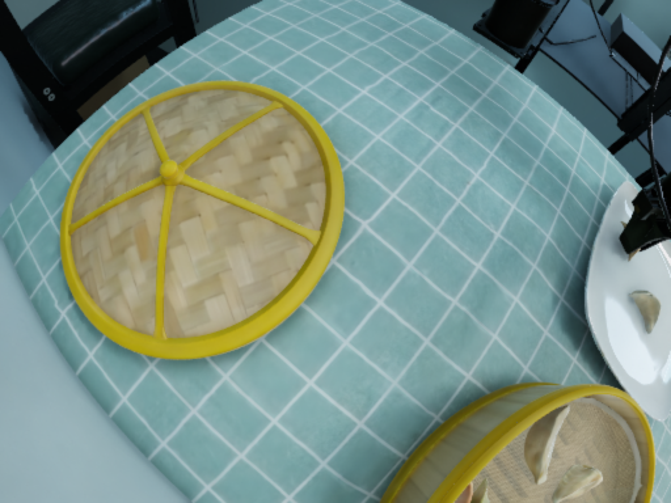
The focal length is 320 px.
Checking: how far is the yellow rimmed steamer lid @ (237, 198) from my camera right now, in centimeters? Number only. 22.0
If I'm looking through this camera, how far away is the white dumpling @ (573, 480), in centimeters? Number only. 16.1
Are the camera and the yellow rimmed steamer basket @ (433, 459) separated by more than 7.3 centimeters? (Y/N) Y
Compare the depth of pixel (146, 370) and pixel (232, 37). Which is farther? pixel (232, 37)
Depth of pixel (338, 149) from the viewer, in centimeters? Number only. 27.8
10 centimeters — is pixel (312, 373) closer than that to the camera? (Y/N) N
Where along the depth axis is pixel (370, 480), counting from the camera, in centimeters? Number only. 19.3
